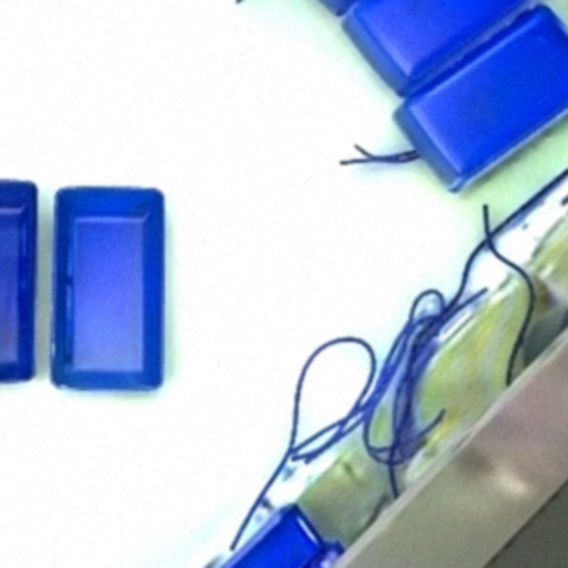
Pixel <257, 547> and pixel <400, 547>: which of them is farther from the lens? pixel <257, 547>
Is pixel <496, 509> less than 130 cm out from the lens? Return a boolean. true
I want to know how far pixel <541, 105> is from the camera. ~101.8 cm
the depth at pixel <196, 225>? ~100.8 cm
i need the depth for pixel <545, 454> ~58.8 cm
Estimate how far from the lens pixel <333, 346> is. ~100.4 cm
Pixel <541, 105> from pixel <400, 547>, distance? ~52.0 cm
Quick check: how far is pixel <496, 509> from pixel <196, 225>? ~47.0 cm
